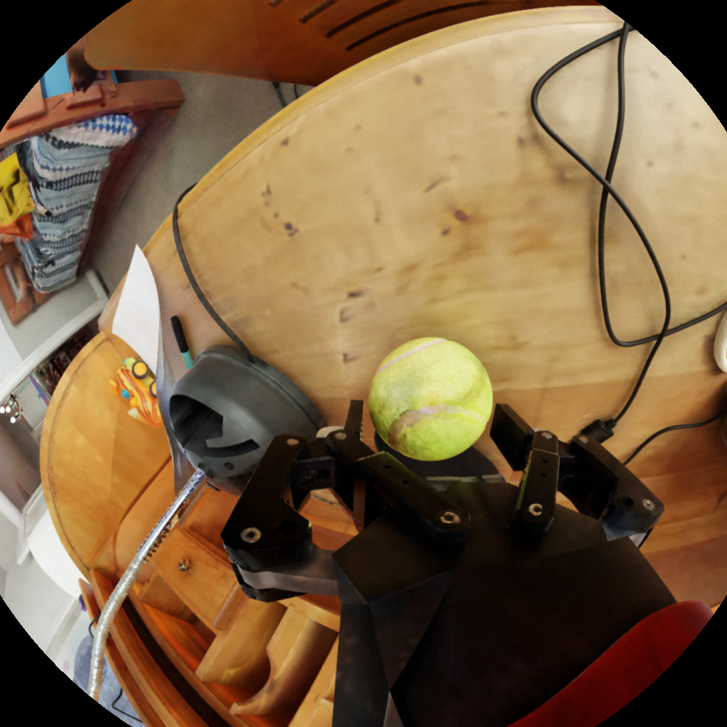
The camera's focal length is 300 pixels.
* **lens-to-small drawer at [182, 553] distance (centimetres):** 32.7
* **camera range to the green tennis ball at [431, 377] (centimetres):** 11.9
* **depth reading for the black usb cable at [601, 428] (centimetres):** 13.8
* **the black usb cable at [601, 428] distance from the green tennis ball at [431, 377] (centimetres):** 12.5
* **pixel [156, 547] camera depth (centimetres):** 15.9
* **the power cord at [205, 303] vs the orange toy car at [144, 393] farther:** orange toy car
